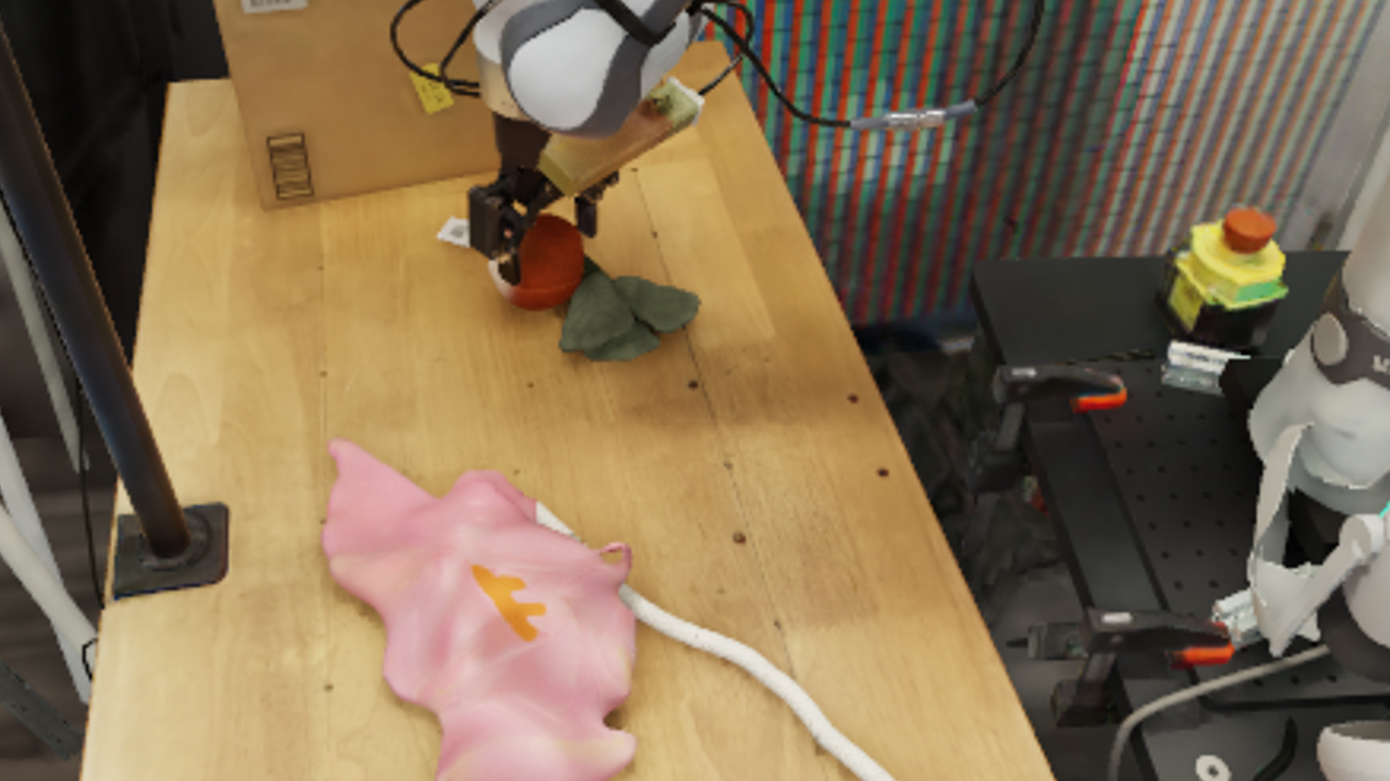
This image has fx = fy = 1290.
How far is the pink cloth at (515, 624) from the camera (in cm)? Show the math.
Physical size ≈ 16.5 cm
Edge pixels: (384, 628), (634, 622)
Size in the image = √((634 - 384)² + (628 - 622)²) = 250 px
Distance = focal length × physical size / size in the image = 1290 × 16.5 / 250 = 85.1 cm
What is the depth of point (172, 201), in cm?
121.9
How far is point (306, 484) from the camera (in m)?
0.976
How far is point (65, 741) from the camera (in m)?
1.703
